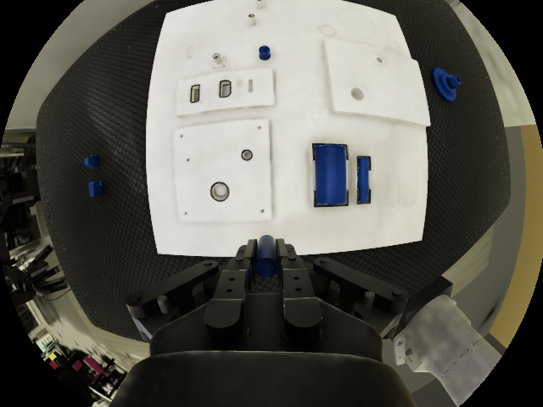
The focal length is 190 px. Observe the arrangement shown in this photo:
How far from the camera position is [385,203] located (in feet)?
0.700

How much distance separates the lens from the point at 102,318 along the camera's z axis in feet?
0.873

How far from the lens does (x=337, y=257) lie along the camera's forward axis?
23.1 centimetres

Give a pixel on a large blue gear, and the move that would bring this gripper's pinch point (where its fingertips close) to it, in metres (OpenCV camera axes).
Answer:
(438, 79), offset (0.274, -0.241, 0.027)

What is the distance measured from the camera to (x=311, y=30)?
0.577 feet

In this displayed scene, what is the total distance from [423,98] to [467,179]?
179 millimetres

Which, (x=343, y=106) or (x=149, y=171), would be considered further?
(x=149, y=171)

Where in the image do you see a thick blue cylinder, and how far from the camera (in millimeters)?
[328,156], 173 millimeters

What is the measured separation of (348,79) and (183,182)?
225 millimetres

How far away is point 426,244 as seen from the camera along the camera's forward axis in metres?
0.231

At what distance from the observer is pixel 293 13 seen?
6.70 inches

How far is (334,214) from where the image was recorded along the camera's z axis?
216 mm

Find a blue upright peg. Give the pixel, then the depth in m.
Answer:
(268, 264), 0.124 m

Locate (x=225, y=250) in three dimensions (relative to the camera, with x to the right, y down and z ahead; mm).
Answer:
(-56, 57, 223)

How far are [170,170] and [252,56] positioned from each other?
0.568 ft

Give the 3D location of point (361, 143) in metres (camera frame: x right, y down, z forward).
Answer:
(0.107, -0.071, 0.202)

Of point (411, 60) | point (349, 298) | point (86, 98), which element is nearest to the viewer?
point (349, 298)

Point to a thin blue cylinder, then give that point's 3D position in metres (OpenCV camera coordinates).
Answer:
(363, 175), at (0.102, -0.032, 0.193)

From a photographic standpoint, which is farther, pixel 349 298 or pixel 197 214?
pixel 197 214

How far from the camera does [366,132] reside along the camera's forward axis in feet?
0.654

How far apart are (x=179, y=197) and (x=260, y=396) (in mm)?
219
